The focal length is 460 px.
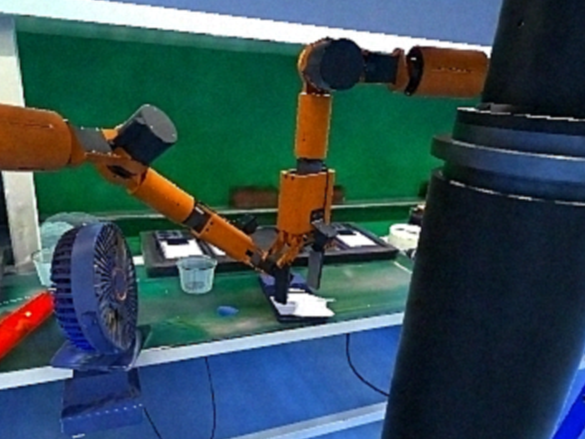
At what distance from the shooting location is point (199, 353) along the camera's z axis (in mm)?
599

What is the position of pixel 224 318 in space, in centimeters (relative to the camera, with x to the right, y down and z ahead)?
(-10.1, 15.2, 65.5)

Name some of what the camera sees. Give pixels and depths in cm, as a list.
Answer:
- dark blue desk fan (85, 280): 44.1 cm
- black tray (335, 254): 89.4 cm

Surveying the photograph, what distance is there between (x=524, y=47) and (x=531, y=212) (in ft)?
0.384

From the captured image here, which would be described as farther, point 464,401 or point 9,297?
point 9,297

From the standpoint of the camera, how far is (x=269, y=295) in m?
0.721

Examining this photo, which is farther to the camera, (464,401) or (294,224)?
(294,224)

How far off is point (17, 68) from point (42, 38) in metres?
0.368

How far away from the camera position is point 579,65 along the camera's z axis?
329 millimetres

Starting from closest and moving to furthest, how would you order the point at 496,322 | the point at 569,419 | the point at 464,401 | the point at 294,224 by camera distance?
the point at 496,322
the point at 464,401
the point at 294,224
the point at 569,419

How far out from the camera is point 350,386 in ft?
5.444

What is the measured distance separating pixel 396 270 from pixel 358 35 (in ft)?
1.426

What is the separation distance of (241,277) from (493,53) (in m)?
0.546

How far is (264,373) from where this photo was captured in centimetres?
169.3

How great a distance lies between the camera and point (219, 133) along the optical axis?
47.50 inches

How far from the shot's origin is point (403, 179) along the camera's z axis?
149.3 centimetres

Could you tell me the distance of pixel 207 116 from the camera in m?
1.183

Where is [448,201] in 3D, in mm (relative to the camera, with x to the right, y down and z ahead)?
(124, -11, 374)
